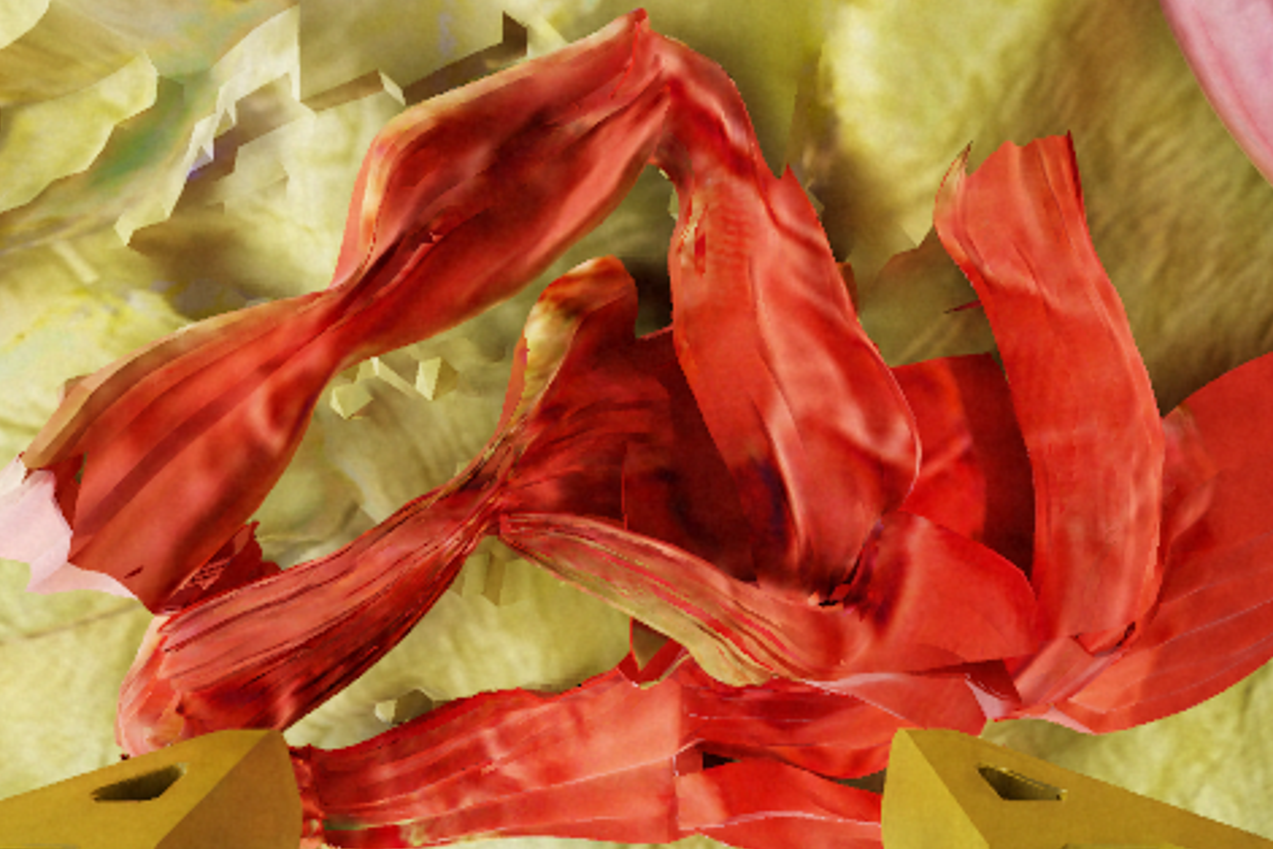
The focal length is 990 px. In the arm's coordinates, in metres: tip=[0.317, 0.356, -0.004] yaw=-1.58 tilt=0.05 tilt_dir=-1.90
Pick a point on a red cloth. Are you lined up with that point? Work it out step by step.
Red cloth: pixel (898, 596)
Spot straight below the gripper: (590, 533)
Offset right in the image: about 0.036 m
Offset up in the image: about 0.001 m
Image right, in the arm's axes = (cos(yaw), sin(yaw)) = (cos(-1.58), sin(-1.58)) = (-0.009, -1.000)
Image up, in the arm's axes = (-sin(yaw), cos(yaw)) = (1.000, -0.009)
Move = offset right * image right + offset up * image up = 0.036 * (-0.009, -1.000) + 0.001 * (1.000, -0.009) = (0.001, -0.036) m
Target = tip + move = (0.317, 0.356) + (0.001, -0.036) = (0.318, 0.320) m
Length of the move = sqrt(0.001^2 + (-0.036)^2) = 0.036 m
Lined up (within 0.02 m)? 0.036 >= 0.02, so no
